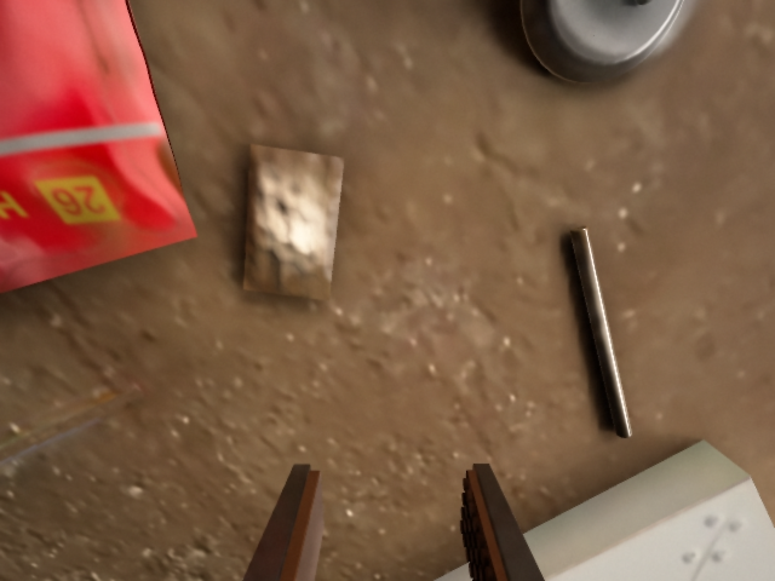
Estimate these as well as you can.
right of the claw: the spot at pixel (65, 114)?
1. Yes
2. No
2. No
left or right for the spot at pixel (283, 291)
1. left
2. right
1. left
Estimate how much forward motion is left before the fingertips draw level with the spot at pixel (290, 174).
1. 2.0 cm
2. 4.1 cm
2. 4.1 cm
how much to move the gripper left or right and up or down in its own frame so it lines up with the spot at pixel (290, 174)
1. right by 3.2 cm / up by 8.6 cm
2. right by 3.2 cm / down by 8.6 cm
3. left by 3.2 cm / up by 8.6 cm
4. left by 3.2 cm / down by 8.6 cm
3. left by 3.2 cm / up by 8.6 cm
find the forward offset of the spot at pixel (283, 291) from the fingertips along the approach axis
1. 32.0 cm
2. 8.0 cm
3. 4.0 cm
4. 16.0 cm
3. 4.0 cm
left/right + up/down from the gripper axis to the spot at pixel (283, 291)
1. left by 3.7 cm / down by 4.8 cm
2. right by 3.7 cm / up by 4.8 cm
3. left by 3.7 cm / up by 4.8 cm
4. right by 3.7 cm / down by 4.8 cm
3. left by 3.7 cm / up by 4.8 cm
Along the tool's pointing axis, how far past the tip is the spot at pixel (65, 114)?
1.6 cm
